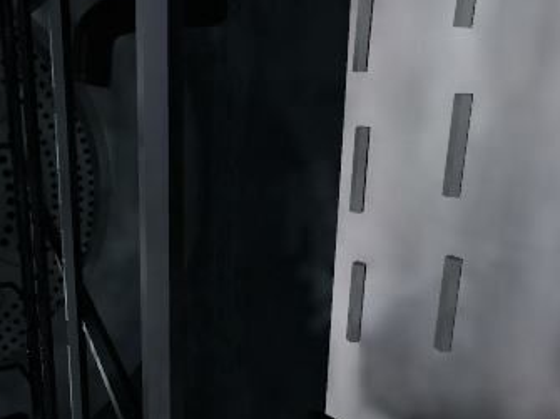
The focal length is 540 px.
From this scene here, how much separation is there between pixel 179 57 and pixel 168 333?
3.2 centimetres

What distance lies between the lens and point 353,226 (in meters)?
0.082

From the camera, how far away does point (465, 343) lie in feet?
0.226

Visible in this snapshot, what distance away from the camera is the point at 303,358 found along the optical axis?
1.183ft

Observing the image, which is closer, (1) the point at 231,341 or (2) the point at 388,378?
(2) the point at 388,378

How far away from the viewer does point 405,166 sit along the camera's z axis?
0.073 metres

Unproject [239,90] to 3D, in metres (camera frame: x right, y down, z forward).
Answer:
(-0.031, -0.089, 0.402)

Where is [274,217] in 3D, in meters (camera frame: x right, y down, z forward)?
(-0.005, 0.006, 0.401)

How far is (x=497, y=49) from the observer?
6.1 centimetres

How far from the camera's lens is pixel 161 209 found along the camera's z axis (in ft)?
0.199

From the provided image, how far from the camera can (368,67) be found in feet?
0.251

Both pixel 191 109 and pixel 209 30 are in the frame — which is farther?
pixel 191 109

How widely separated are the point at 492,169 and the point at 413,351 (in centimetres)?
2.7

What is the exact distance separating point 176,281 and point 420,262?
0.104ft

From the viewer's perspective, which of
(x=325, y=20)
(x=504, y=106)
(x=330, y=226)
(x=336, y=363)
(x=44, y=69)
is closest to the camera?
(x=504, y=106)

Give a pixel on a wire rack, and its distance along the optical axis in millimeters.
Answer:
(156, 77), 57 millimeters

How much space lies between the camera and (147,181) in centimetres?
6.0

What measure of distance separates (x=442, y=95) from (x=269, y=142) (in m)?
0.323
